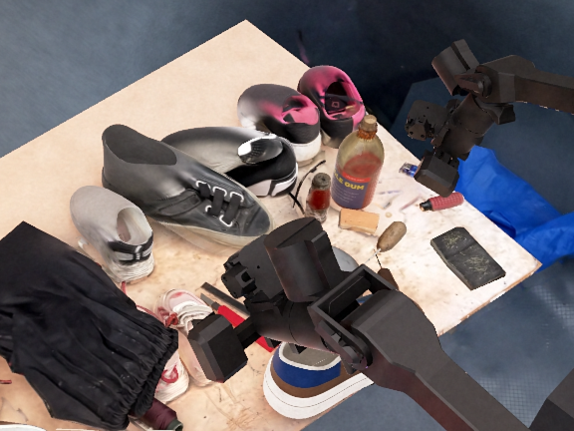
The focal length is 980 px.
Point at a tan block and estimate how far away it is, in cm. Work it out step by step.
Location: (356, 217)
Opposite edges: (339, 218), (377, 224)
Size in pixels = √((377 - 339)² + (224 - 218)²) = 38 px
Real size ≈ 6.2 cm
Depth = focal length × real size / size in pixels = 980 × 6.2 / 38 = 159.9 cm
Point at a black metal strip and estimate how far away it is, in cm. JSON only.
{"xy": [223, 295], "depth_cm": 146.3}
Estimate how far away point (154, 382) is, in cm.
128.7
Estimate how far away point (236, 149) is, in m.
1.511
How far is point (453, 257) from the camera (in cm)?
152.5
